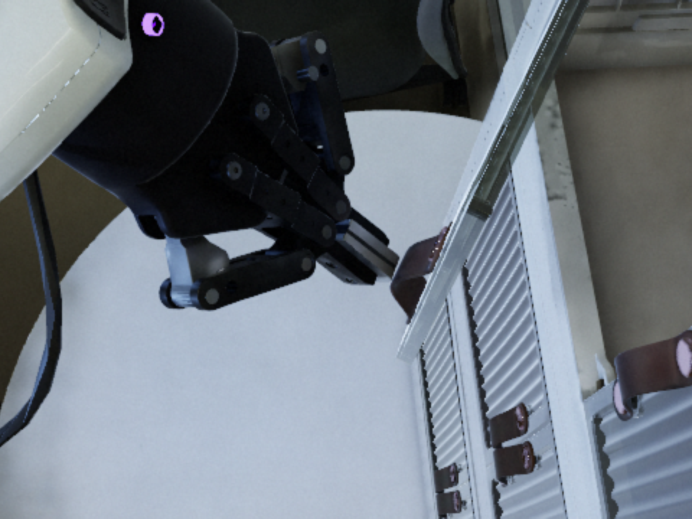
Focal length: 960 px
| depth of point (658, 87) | 24 inches |
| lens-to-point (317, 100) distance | 15 inches |
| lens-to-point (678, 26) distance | 23 inches |
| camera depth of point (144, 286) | 44 inches |
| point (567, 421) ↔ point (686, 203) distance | 6 inches |
